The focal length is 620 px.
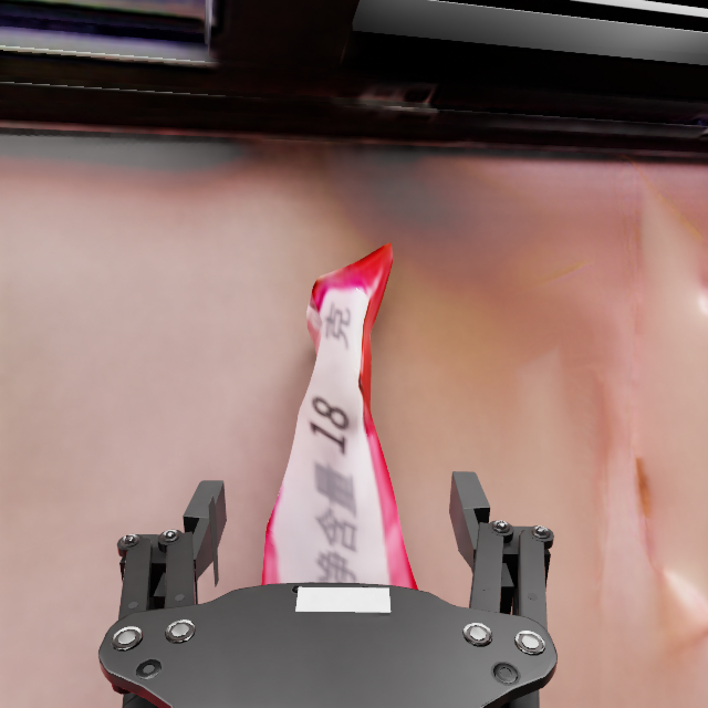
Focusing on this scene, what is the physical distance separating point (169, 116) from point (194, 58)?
0.086ft

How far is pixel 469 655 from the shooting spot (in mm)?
120

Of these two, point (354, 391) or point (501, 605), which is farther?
point (354, 391)

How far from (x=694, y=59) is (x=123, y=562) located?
347mm

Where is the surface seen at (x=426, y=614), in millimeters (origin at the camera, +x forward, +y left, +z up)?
(130, -15, -55)

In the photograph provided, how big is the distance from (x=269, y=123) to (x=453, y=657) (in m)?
0.24

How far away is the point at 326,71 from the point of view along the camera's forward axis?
27.9cm

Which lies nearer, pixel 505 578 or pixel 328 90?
pixel 505 578

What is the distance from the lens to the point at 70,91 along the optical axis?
252mm

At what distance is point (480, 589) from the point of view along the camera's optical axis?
0.14 metres

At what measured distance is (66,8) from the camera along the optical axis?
25.5 centimetres

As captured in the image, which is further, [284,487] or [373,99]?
[373,99]

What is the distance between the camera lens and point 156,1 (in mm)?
257

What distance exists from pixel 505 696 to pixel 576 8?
1.097 feet

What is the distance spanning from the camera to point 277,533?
198 millimetres

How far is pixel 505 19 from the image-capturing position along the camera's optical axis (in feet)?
0.94

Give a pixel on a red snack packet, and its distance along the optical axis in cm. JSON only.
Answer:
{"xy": [310, 520], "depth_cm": 19.8}

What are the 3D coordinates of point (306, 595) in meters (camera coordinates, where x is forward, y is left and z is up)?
(0.134, 0.010, -0.053)
